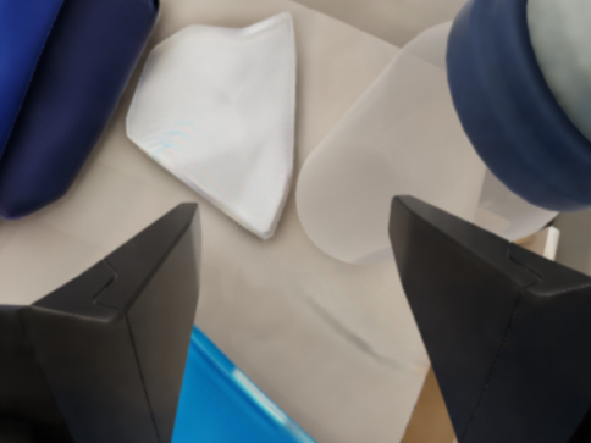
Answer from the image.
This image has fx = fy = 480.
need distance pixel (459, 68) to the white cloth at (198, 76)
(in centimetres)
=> 19.3
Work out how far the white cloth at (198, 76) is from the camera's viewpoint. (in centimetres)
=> 27.4
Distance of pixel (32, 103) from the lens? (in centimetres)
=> 24.2
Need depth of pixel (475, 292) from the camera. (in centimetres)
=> 7.5
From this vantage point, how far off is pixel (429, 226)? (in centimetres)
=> 9.0
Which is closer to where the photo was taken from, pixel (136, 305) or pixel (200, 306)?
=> pixel (136, 305)
